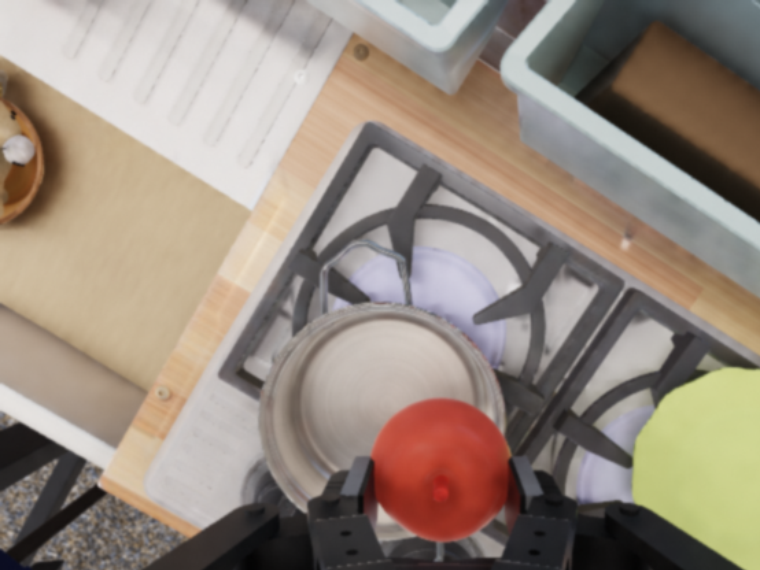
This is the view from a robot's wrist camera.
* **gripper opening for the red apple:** 0.045m
